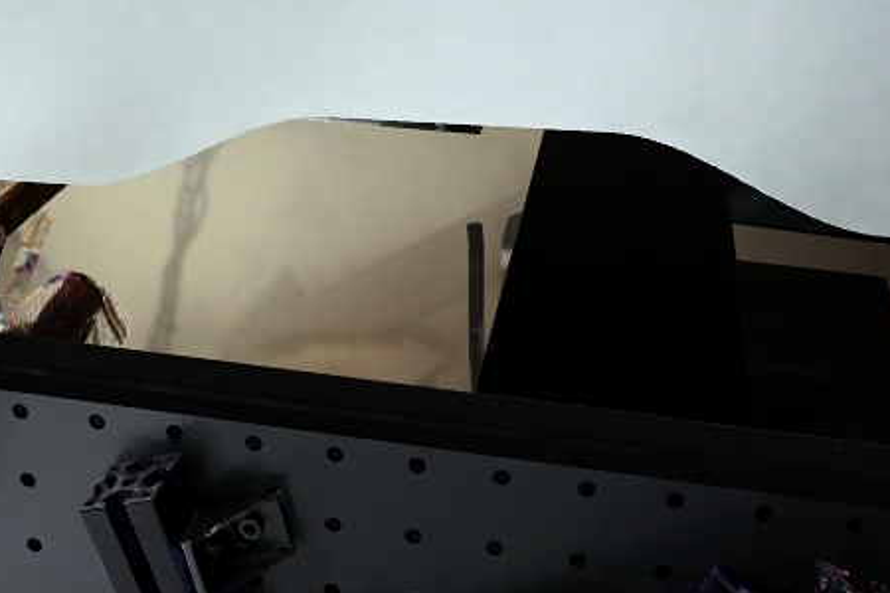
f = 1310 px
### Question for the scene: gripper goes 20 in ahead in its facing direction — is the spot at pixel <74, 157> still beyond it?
no

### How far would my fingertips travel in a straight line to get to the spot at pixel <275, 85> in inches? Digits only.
13.9

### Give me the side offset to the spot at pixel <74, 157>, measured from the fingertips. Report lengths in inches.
4.4 left

